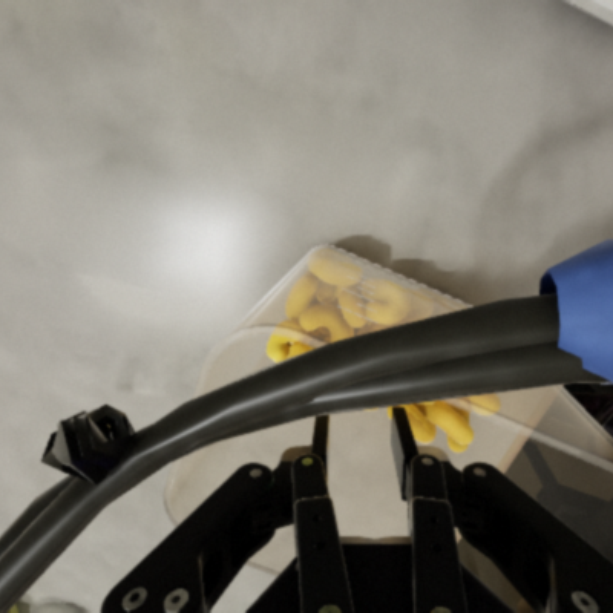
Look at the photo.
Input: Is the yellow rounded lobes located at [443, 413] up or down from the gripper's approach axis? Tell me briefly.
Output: You'd move down.
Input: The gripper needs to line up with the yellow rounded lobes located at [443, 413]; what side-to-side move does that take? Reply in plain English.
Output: 5.4 centimetres to the right to line up with the yellow rounded lobes located at [443, 413].
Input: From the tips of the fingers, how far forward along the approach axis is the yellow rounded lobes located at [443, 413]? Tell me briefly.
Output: Looks like 3.4 centimetres.
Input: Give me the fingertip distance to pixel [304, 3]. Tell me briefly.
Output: It's 23.0 centimetres.
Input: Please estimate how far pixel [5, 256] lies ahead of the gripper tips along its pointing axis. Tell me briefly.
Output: 10.9 centimetres forward.
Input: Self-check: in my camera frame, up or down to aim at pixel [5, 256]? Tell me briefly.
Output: Up, toward pixel [5, 256].
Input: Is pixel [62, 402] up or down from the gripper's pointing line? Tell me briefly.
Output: The gripper should go down.
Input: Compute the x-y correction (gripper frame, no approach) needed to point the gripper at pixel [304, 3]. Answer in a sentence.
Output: It's 3.0 centimetres to the left and 21.7 centimetres up in the gripper's frame.
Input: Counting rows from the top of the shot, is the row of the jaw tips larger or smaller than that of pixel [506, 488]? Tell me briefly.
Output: The row number is smaller for the jaw tips.
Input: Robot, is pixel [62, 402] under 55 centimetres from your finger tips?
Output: yep
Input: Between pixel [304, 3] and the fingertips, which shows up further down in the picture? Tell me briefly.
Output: In the picture, the fingertips appear further down.
